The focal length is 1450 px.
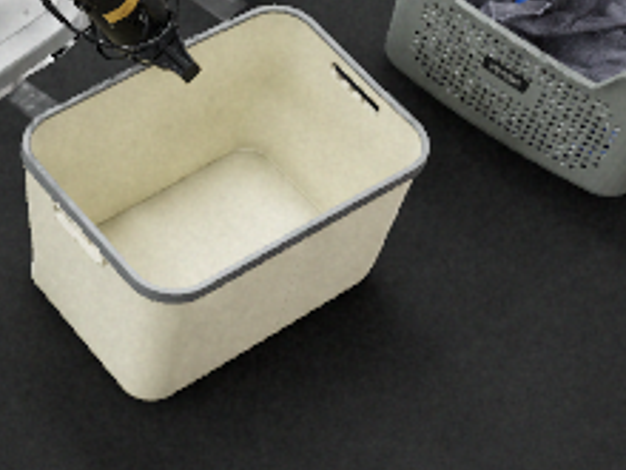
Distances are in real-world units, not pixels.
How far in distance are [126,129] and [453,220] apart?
15.67 inches

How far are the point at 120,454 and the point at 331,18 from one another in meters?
0.665

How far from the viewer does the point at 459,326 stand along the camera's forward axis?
5.103 feet

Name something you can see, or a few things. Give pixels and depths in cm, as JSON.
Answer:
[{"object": "cream plastic storage box", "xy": [123, 175], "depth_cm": 150.1}]

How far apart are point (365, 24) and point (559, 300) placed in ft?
1.418

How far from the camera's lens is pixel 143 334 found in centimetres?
131.4

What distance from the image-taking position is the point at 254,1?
1.794 m

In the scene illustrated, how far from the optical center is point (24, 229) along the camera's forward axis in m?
1.519

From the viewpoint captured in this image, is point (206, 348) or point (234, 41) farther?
point (234, 41)

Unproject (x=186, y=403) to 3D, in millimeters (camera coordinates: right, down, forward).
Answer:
(-125, 166, 1429)

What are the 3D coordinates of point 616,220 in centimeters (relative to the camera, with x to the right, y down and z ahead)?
(33.4, -1.4, 168.8)

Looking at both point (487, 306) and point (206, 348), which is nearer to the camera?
point (206, 348)

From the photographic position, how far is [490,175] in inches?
66.71

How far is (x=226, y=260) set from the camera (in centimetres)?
153.9

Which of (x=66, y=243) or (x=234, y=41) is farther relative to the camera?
(x=234, y=41)

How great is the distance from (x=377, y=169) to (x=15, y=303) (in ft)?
1.288

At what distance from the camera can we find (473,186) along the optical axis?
1679mm

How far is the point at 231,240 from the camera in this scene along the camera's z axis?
155.7cm
